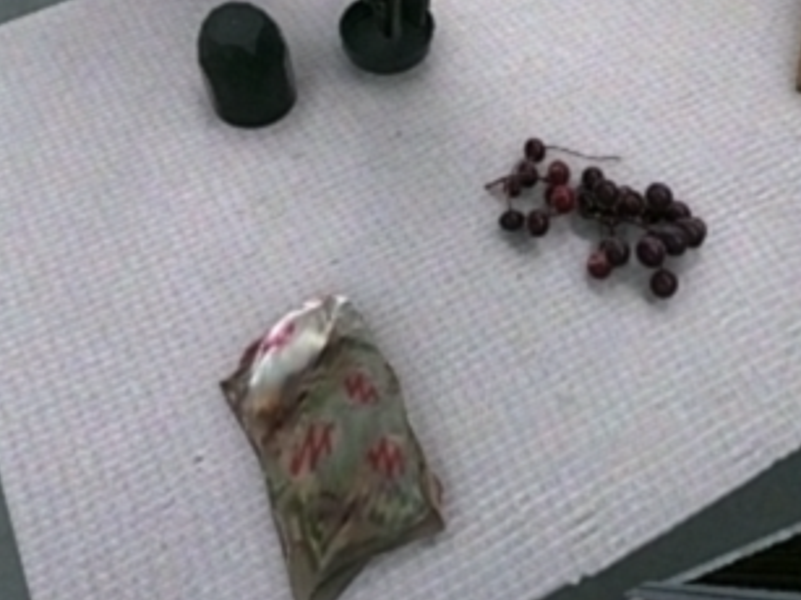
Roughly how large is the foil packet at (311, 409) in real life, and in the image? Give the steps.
Actual size ≈ 16.0 cm
Edge pixels: (276, 325), (373, 557)
Apparent size = √((373 − 276)² + (557 − 325)²) = 251 px
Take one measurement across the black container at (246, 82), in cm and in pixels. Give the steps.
Actual size ≈ 6.9 cm
Edge pixels: (203, 79), (289, 50)
Apparent size = √((289 − 203)² + (79 − 50)²) = 91 px
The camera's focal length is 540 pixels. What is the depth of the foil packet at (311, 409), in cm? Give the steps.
Depth = focal length × actual size ÷ apparent size = 540 × 16.0 ÷ 251 = 34.4 cm
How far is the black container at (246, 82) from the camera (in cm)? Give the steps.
Depth = focal length × actual size ÷ apparent size = 540 × 6.9 ÷ 91 = 40.9 cm
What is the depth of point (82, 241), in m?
0.414
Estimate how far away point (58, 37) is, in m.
0.486
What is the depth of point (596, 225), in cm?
40.5
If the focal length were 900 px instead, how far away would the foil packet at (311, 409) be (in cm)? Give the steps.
Depth = focal length × actual size ÷ apparent size = 900 × 16.0 ÷ 251 = 57.4 cm
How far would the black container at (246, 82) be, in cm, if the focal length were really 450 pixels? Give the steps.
Depth = focal length × actual size ÷ apparent size = 450 × 6.9 ÷ 91 = 34.1 cm
